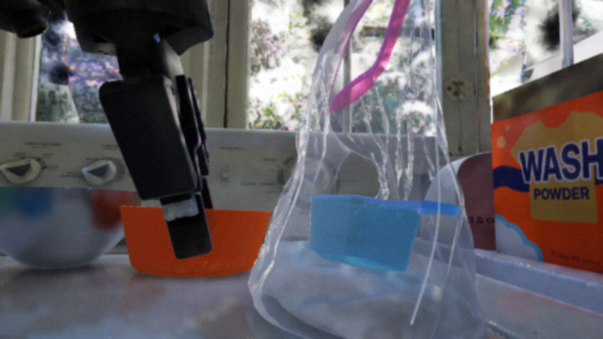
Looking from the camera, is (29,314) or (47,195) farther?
(47,195)

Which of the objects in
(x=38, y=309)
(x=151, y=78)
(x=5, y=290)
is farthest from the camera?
(x=5, y=290)

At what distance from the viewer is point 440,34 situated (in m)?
0.902

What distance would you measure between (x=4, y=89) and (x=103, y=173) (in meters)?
0.457

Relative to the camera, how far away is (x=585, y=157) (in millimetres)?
360

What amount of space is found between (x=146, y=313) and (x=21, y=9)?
194mm

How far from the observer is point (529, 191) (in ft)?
1.395

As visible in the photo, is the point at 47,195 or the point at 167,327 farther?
the point at 47,195

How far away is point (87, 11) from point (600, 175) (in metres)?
0.444

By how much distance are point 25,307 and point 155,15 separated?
16.0 cm

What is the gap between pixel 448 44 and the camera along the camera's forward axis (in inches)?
35.45

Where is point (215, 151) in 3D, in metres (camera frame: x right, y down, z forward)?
(-0.130, -0.028, 0.524)

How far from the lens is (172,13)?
0.579 feet

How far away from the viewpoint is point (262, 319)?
16.7 cm

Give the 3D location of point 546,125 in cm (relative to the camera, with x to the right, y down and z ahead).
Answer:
(28.5, -5.1, 40.5)

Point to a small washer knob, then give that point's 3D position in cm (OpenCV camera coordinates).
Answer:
[26,169], at (-35.8, 0.1, 45.5)

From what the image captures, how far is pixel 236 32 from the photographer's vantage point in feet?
2.731

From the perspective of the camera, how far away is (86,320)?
6.23 inches
